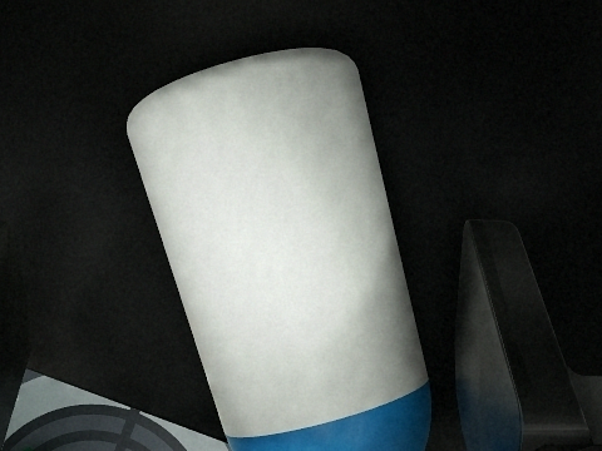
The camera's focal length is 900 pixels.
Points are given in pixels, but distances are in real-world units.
The Euclidean distance from the point at 526,407 to the point at 138,262 measures 7.2 cm.
Relative to the camera, the point at 138,262 sits at a depth of 14.1 cm.
The camera is separated from the point at 216,292 by 11.3 cm.
The distance of the point at 404,110 from the point at 444,313 is about 3.3 cm.
